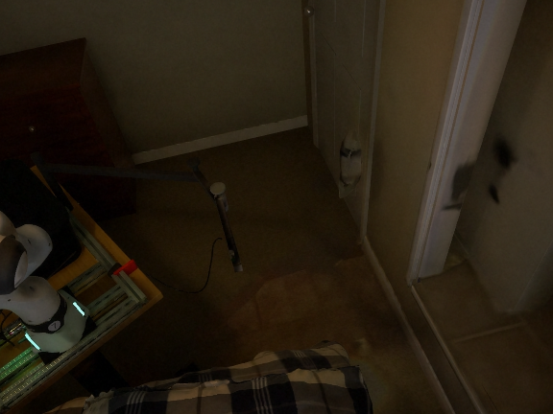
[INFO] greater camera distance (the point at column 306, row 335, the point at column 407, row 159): the point at column 306, row 335
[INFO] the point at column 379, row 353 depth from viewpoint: 2.02m
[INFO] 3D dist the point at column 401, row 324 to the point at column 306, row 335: 0.43m
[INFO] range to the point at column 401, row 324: 2.09m
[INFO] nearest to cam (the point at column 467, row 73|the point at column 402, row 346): the point at column 467, row 73
